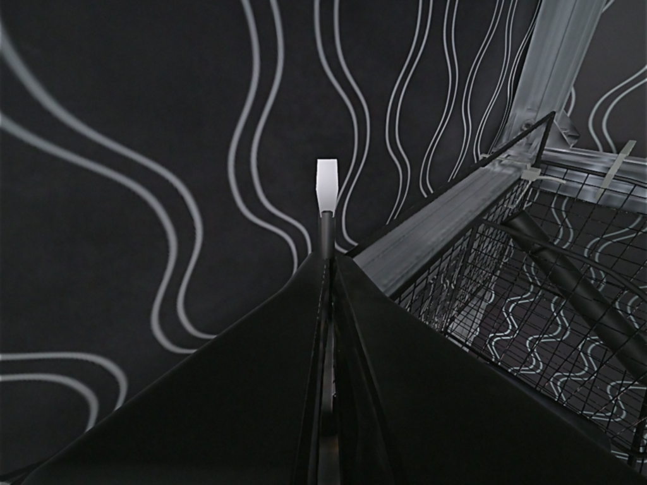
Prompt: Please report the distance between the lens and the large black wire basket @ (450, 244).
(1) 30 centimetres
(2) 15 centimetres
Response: 2

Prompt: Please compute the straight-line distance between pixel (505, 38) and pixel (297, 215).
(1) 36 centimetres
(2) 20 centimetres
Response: 2

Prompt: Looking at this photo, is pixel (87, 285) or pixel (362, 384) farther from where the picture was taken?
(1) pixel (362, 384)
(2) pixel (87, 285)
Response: 2

